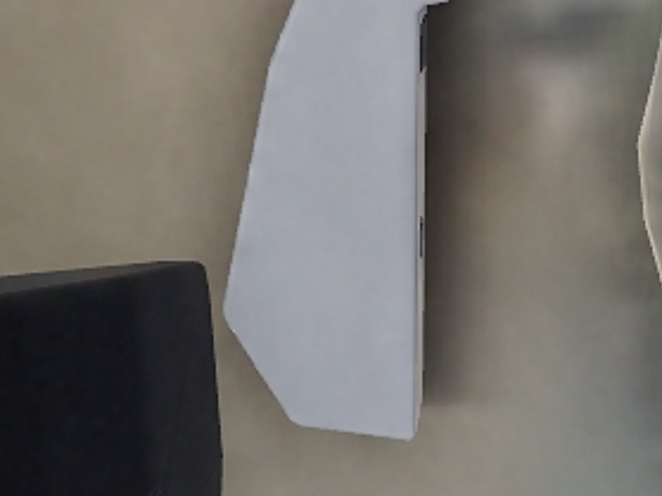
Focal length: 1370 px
Camera-to-surface at [456, 359] range?
Answer: 116 millimeters
Estimate the distance between the camera and the surface at [231, 478].
Answer: 123 millimeters
Where along the depth axis is the surface at [340, 478], counting from the camera?
Answer: 122 millimeters
From this vantage point, how far off is the surface at [592, 492]?
Answer: 119 millimeters
Is the surface at [387, 148] farther from the camera than the surface at [205, 359]?
Answer: yes
Looking at this photo, what's the depth of the surface at [620, 224]?
Answer: 111 millimeters
